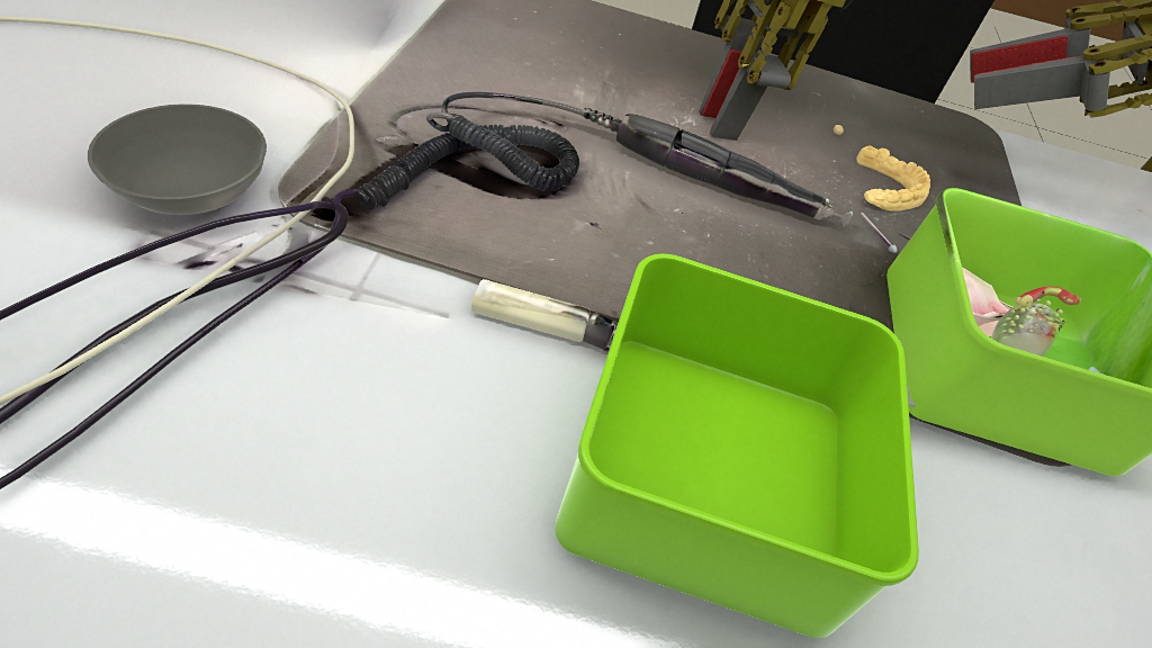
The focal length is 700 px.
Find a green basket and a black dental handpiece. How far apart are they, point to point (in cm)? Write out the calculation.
Green basket: pixel (800, 452), depth ≈ 36.0 cm
Black dental handpiece: pixel (708, 165), depth ≈ 48.9 cm
Gap in the image plane ≈ 17.8 cm
Depth gap = 48.9 − 36.0 = 12.9 cm
Distance = √(gap in the image plane² + depth gap²) = √(17.8² + 12.9²) = 22.0 cm
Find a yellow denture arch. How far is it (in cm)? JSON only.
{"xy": [914, 180], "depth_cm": 54.3}
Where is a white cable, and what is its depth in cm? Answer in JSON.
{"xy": [107, 343], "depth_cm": 32.5}
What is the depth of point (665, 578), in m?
0.297
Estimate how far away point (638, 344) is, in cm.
38.9
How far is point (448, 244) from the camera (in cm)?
41.8
